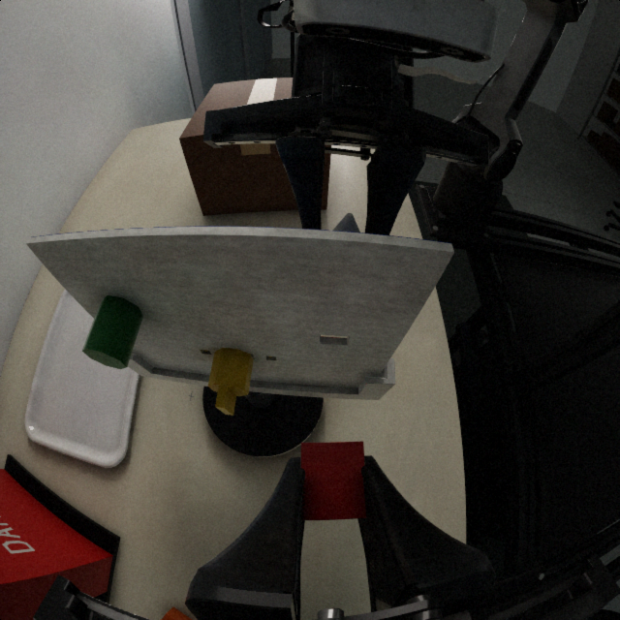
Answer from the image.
In terms of distance to the camera, between the red block at (332, 481) and the green cylinder at (116, 321) the larger belongs to the green cylinder.
Taking point (421, 31) as the reference, the upright panel at (300, 299) is farther away by 70mm.
The stand at (259, 417) is at a depth of 294mm.
